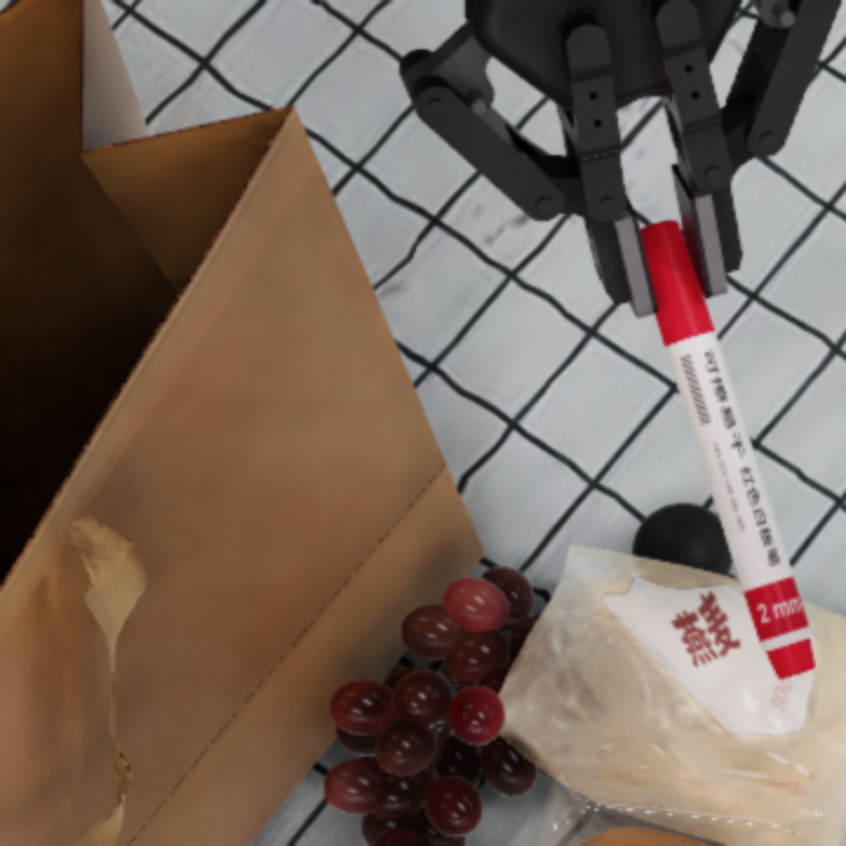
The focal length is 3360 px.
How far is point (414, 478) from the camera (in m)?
1.137
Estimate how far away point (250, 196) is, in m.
0.972
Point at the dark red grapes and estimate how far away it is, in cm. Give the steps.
Pixel: (431, 809)
Edge pixels: (331, 701), (504, 708)
Size in pixels = sqrt((504 - 331)**2 + (708 - 701)**2) = 173 px
Real size ~ 6.0 cm
Depth = focal length * real size / size in pixels = 3360 * 6.0 / 173 = 116.5 cm
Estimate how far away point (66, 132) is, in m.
1.050
